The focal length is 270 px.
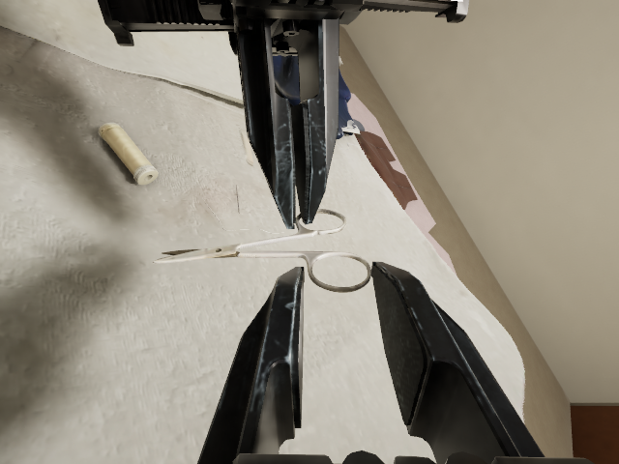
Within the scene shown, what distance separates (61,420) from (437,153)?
1762 mm

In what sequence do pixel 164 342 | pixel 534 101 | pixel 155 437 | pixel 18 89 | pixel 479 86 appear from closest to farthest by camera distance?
pixel 155 437 → pixel 164 342 → pixel 18 89 → pixel 534 101 → pixel 479 86

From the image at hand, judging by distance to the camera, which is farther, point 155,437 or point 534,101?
point 534,101

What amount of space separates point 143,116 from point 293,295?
0.273 metres

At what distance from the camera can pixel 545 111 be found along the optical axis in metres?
1.224

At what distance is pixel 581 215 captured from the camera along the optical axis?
1.207 m

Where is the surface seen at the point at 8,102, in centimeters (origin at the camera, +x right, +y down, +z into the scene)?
(-21.6, -9.3, 19.0)

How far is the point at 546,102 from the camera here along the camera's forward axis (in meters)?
1.217

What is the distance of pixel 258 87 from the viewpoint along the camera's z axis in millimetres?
93

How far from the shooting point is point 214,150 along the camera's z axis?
0.952ft

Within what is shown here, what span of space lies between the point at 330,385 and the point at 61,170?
10.15 inches

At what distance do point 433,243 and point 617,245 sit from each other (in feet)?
2.784

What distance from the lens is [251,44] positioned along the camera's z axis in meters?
0.088

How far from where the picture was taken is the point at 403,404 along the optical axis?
0.067 meters

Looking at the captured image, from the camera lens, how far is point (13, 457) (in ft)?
0.363

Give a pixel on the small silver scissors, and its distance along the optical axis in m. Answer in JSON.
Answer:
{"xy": [202, 254], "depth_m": 0.104}

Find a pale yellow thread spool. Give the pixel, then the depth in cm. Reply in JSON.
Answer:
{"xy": [126, 154], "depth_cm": 21.2}

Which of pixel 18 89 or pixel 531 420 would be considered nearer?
pixel 18 89

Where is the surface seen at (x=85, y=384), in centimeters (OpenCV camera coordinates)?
(-11.6, 7.9, 13.7)
